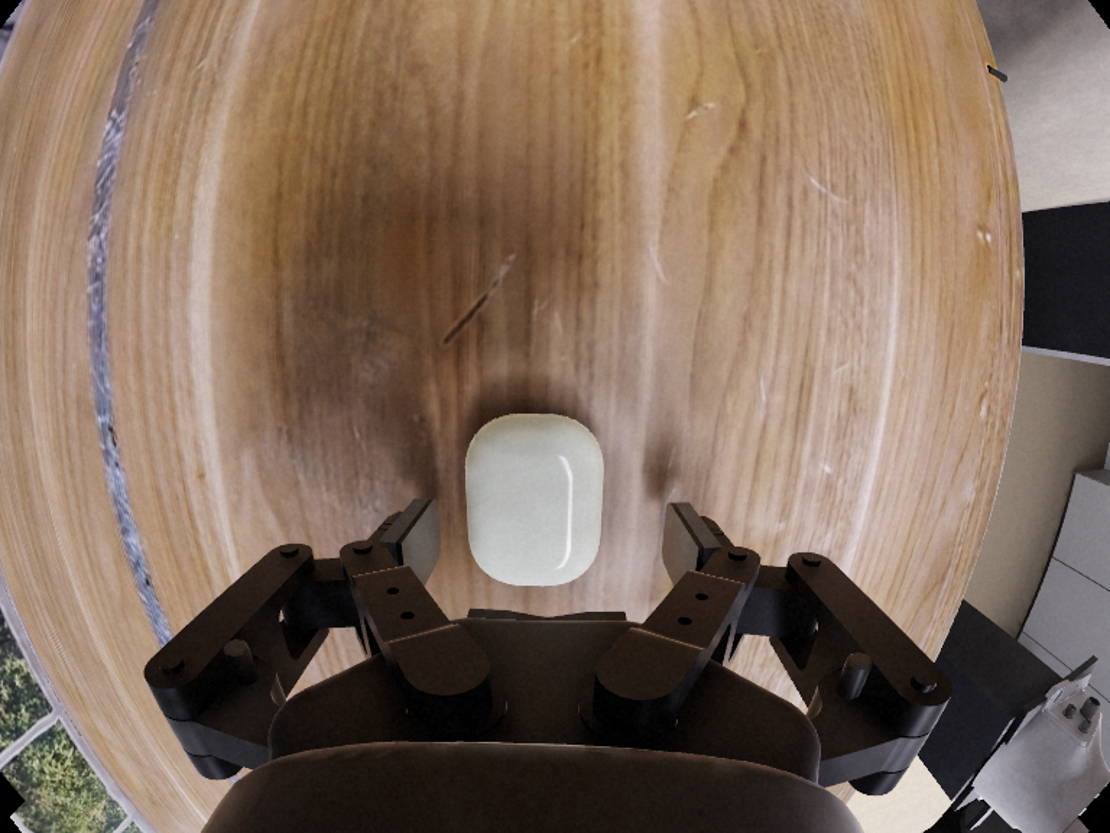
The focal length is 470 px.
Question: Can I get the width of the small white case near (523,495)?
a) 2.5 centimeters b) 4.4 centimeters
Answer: b

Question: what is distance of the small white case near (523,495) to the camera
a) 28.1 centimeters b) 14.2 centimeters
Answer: b

